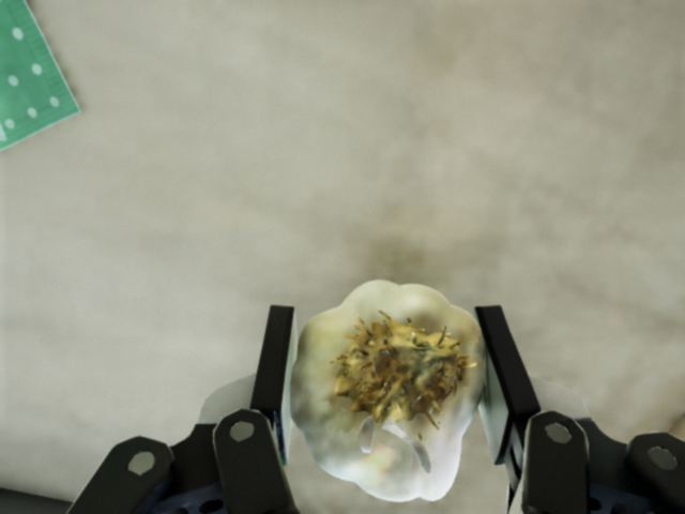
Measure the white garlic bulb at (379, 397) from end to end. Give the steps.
Actual size: about 5.1 cm
Edge pixels: (352, 481), (418, 283)
Apparent size = sqrt((418 - 352)^2 + (481 - 283)^2) = 209 px
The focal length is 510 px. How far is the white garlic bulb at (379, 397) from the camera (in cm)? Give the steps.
Distance from the camera = focal length * actual size / apparent size = 510 * 5.1 / 209 = 12.4 cm
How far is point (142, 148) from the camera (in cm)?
15.5
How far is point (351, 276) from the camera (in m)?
0.17
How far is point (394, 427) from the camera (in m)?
0.11
